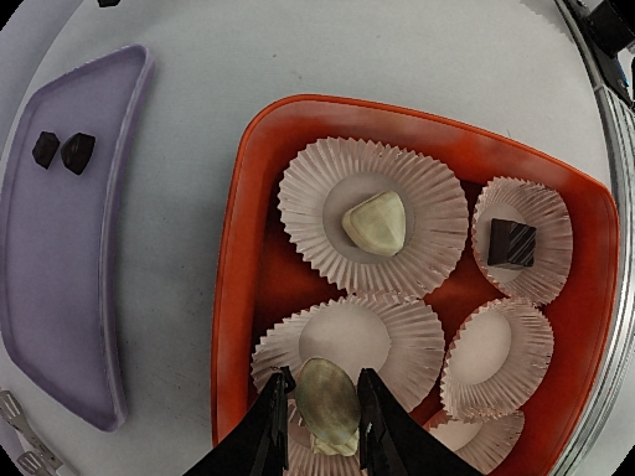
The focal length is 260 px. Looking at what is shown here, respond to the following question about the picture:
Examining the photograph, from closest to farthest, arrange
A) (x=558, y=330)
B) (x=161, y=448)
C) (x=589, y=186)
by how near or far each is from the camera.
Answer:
(x=589, y=186)
(x=558, y=330)
(x=161, y=448)

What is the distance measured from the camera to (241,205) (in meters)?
0.090

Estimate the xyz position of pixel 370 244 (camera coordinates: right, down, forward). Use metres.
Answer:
(0.023, 0.003, 0.112)

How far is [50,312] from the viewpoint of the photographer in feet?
0.428

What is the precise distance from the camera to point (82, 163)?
0.130 m

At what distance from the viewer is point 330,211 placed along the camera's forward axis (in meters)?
0.129

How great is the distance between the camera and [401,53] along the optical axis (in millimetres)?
137

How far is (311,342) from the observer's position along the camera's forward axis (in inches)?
4.95

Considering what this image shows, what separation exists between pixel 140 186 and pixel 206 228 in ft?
0.189

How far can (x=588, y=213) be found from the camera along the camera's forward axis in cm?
9.2

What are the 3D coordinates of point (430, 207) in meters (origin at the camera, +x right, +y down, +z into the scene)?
(0.056, -0.015, 0.121)

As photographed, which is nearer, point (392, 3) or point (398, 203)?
point (398, 203)

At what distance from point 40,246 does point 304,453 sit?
0.263m

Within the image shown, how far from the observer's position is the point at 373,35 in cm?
13.8

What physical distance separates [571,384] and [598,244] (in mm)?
82

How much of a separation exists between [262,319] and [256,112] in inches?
4.53

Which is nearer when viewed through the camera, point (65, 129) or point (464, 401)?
point (464, 401)
